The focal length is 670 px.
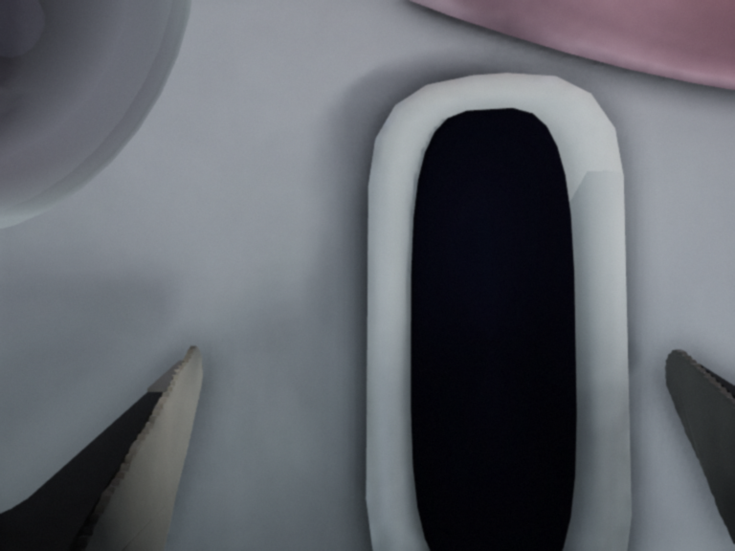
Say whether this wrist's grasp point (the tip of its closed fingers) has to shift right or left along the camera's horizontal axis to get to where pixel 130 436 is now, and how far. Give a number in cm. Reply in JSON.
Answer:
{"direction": "left", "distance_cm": 3.0}

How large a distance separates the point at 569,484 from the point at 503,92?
0.044 m

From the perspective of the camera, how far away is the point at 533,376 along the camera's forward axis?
7.1 cm

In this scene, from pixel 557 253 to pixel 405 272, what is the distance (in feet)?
0.056

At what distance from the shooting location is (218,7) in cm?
10.4

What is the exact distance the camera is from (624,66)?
3.45 inches

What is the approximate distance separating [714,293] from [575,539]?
0.123 feet

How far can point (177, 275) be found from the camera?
10.2cm

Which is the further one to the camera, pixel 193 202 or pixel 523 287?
pixel 193 202

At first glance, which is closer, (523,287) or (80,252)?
(523,287)

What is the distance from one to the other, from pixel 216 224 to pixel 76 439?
0.040 meters

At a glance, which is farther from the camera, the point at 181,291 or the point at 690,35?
the point at 181,291

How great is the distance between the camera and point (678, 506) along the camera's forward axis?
8.5 centimetres

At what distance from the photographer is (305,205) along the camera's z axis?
9.9 cm

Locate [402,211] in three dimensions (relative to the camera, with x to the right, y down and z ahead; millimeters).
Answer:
(4, -7, 77)

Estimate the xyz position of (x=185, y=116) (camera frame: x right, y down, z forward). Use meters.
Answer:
(-0.028, -0.025, 0.104)

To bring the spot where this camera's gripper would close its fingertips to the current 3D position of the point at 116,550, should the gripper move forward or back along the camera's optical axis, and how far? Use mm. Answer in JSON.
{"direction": "back", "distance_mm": 28}

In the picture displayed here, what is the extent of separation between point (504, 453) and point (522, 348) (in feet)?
0.037

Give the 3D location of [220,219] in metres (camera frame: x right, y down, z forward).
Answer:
(-0.022, -0.008, 0.101)

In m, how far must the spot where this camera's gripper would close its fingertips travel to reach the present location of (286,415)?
0.027

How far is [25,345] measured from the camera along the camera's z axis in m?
0.107

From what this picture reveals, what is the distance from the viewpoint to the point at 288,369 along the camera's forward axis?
0.319 feet

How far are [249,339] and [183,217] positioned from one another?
22 mm

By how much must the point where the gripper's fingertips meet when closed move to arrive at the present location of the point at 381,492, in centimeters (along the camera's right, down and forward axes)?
(-0.7, 1.4, -0.6)

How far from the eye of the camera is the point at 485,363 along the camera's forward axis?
0.237ft
